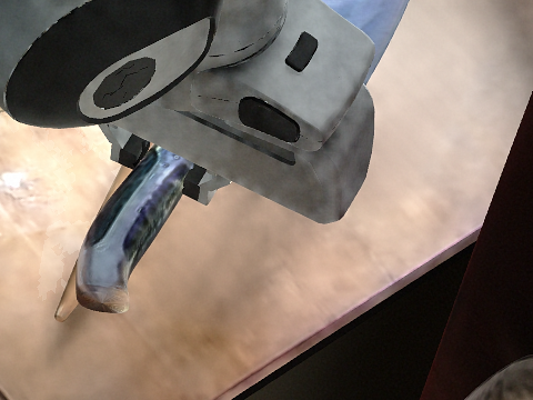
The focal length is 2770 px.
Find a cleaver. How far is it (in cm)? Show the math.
Position in the image: (114, 243)
Opposite edges: (97, 215), (153, 241)
Size in pixels = √((153 − 97)² + (241 − 215)²) = 62 px
Physical size ≈ 3.1 cm
Distance = focal length × physical size ÷ size in pixels = 2770 × 3.1 ÷ 62 = 138.5 cm
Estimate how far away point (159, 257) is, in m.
1.510
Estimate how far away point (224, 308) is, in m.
1.497
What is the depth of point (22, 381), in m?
1.462
